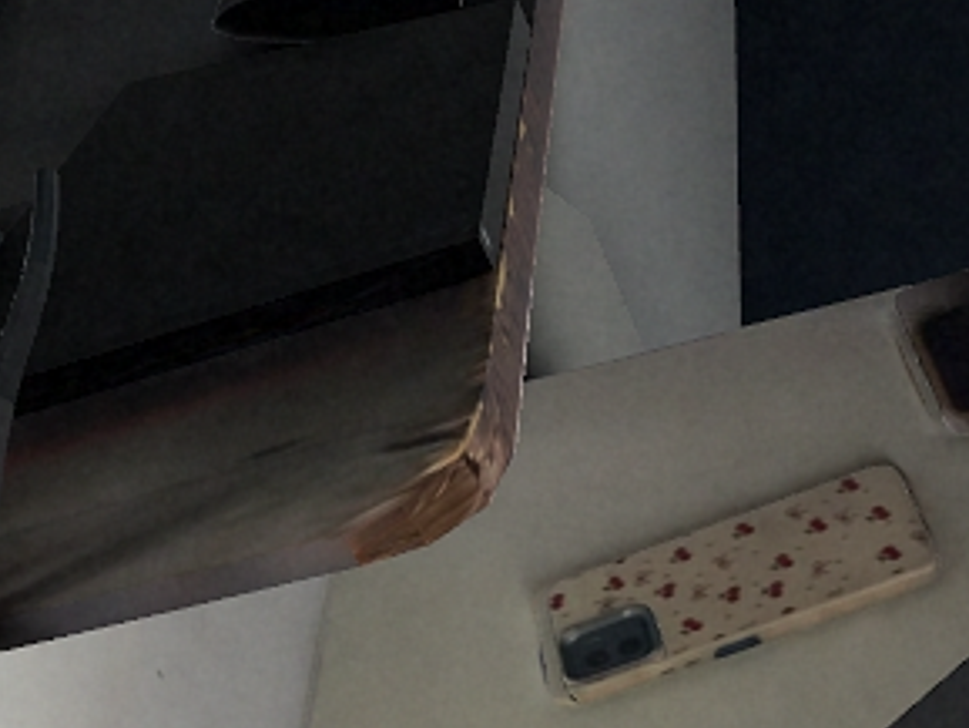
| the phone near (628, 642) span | 17.0 centimetres |
